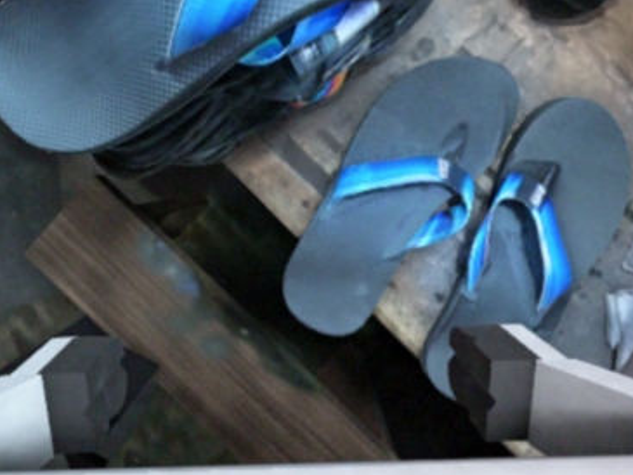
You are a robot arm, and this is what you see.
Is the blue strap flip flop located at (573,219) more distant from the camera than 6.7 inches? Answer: Yes
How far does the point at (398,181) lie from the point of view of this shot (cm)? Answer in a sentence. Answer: The point at (398,181) sits 32.0 centimeters from the camera.
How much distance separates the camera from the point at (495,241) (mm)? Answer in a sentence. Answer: The distance from the camera to the point at (495,241) is 356 millimeters.
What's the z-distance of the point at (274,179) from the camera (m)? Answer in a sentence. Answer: The depth of the point at (274,179) is 0.347 meters.
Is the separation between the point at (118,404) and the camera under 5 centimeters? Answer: No
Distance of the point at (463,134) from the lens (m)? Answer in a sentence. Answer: In camera coordinates, the point at (463,134) has a depth of 0.338 meters.
